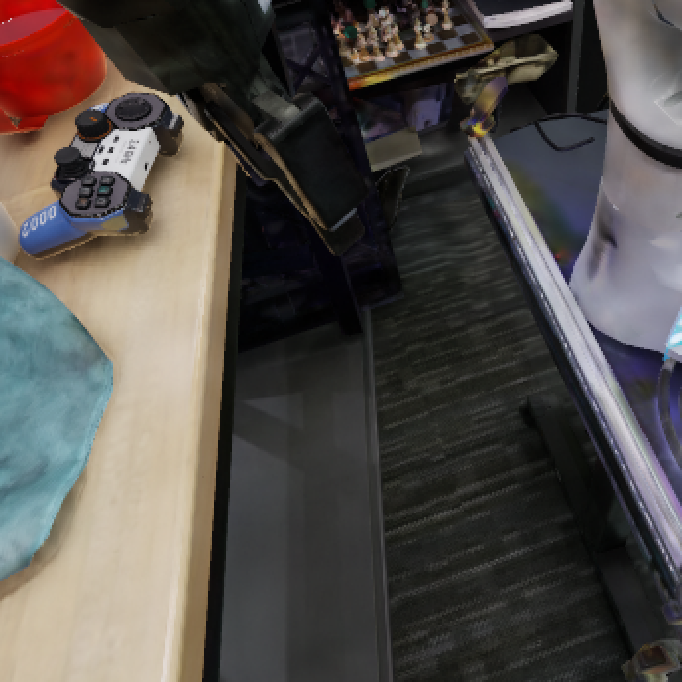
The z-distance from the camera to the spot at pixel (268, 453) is 1.5 m.
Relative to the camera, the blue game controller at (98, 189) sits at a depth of 0.5 m.
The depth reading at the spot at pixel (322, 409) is 1.6 m.
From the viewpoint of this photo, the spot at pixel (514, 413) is 1.5 m away.
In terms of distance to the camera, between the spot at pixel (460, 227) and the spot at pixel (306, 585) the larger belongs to the spot at pixel (460, 227).
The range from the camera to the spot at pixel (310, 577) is 1.4 m.
